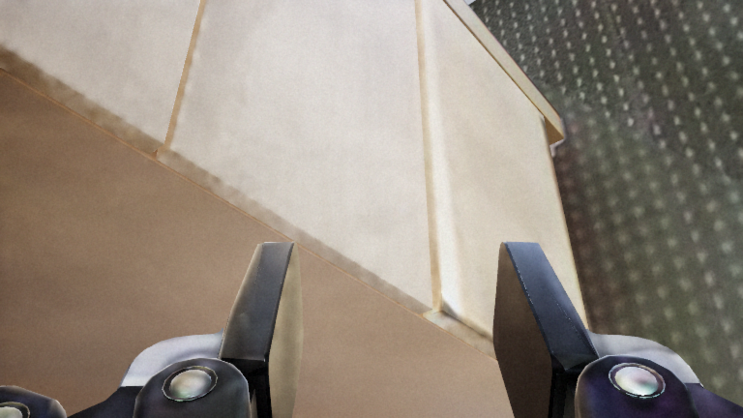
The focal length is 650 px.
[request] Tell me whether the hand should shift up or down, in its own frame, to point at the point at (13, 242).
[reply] The gripper should go down.
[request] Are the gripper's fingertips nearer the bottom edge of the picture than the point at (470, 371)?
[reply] No.
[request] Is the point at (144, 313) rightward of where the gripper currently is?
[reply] No
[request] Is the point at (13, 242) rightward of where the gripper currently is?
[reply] No
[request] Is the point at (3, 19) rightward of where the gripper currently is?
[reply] No
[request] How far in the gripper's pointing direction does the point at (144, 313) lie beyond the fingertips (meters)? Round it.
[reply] The point at (144, 313) is 0.29 m ahead.
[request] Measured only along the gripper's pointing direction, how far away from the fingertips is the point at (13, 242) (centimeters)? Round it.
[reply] Estimated 24 cm.
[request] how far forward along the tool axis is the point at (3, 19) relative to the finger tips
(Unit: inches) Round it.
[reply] About 7 in.
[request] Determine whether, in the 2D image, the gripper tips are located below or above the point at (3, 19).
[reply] The gripper tips appear below the point at (3, 19) in the 2D image.
